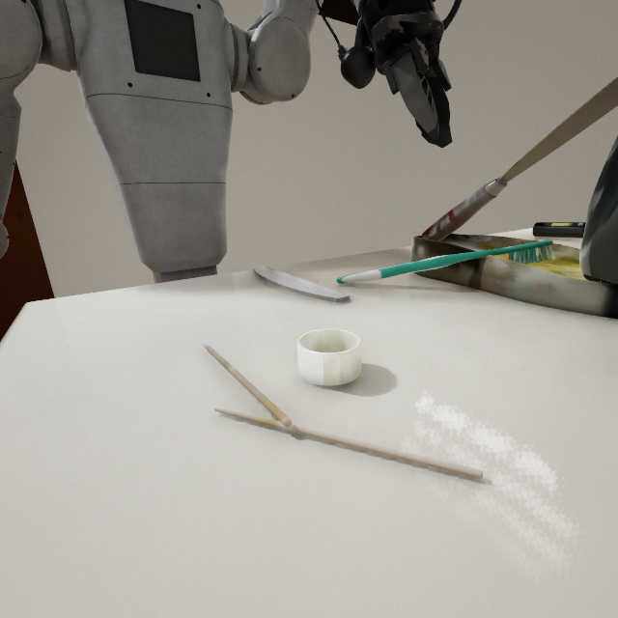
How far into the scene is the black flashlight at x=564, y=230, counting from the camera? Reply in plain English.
The black flashlight at x=564, y=230 lies at roughly 57.8 cm from the camera.

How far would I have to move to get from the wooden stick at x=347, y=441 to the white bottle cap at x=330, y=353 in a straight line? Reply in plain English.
A string stretched from the wooden stick at x=347, y=441 to the white bottle cap at x=330, y=353 would measure 4.2 cm.

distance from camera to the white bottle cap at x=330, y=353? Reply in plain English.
From the viewpoint of this photo, the white bottle cap at x=330, y=353 is 15.0 cm away.

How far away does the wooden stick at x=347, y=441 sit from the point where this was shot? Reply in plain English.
The distance from the camera to the wooden stick at x=347, y=441 comes out to 11.7 cm.

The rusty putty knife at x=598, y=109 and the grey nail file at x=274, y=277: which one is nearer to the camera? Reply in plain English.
Comparing the rusty putty knife at x=598, y=109 and the grey nail file at x=274, y=277, the smaller distance from the camera belongs to the rusty putty knife.

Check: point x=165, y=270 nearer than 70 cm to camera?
yep

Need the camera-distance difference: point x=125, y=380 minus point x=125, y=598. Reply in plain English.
From the camera, point x=125, y=380 is more distant than point x=125, y=598 by 9.4 cm.

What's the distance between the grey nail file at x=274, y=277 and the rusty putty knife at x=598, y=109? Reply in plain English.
Measured in 3D, the distance from the grey nail file at x=274, y=277 to the rusty putty knife at x=598, y=109 is 29.4 cm.

